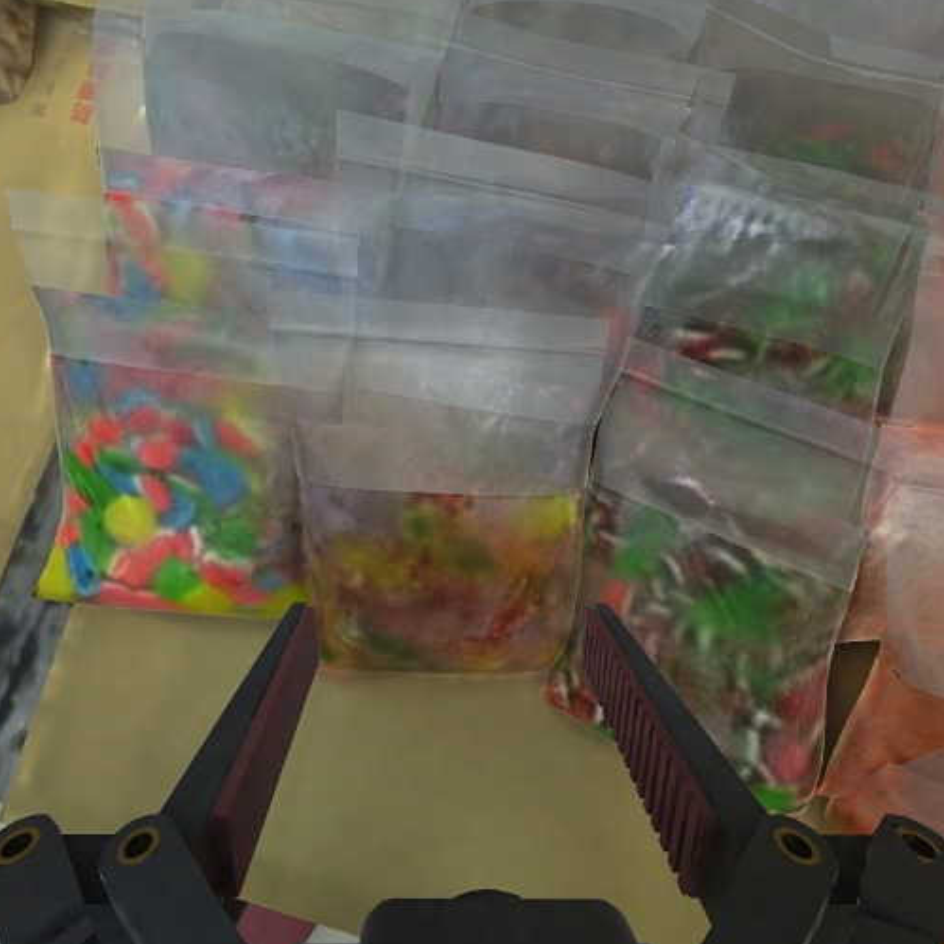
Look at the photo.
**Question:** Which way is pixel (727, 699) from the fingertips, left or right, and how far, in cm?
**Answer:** My estimate is 13.0 cm right.

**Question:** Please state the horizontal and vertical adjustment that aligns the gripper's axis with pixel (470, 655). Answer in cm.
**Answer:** You'd move 1.3 cm right and 5.9 cm down.

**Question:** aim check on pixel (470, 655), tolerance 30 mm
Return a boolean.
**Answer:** false

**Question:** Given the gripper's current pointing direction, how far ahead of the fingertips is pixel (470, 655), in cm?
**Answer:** Around 5.4 cm forward.

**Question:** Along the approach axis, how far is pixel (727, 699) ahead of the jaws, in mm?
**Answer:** Around 35 mm to go.

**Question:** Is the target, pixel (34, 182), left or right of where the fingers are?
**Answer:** Confirmed: left.

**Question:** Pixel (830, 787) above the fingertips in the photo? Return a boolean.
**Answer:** False.

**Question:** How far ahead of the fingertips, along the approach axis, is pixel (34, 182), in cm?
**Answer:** It's 18.9 cm.

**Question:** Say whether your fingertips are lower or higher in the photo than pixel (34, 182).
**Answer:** The fingertips are lower in the photo.

